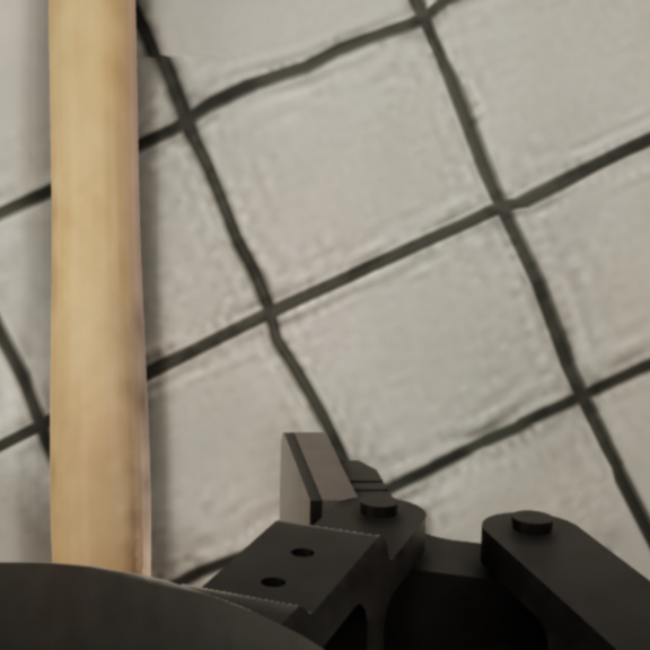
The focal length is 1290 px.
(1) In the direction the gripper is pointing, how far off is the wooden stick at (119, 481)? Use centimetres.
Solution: 1.5cm.
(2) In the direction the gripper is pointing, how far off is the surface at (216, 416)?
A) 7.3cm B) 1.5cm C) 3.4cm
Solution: C)
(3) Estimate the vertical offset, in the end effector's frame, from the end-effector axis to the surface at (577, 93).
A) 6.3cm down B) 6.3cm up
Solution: B)
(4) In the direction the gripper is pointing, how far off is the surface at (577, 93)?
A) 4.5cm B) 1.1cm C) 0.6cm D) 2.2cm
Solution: A)
